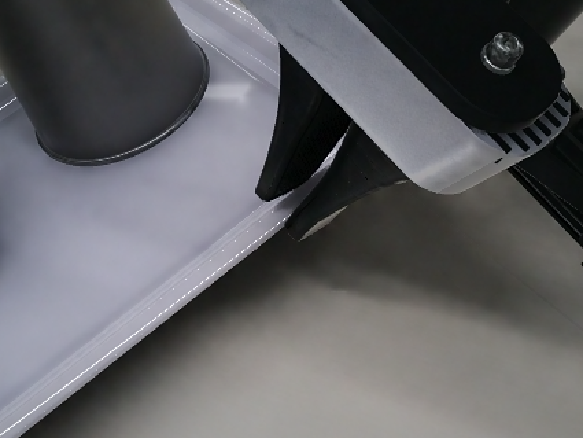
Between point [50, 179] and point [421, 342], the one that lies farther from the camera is point [50, 179].
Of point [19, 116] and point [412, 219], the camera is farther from point [19, 116].
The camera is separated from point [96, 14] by 289 millimetres.
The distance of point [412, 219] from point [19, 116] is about 201 millimetres.
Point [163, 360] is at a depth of 289 millimetres.
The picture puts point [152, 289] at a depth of 279 millimetres.
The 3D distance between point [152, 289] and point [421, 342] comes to 100 millimetres.
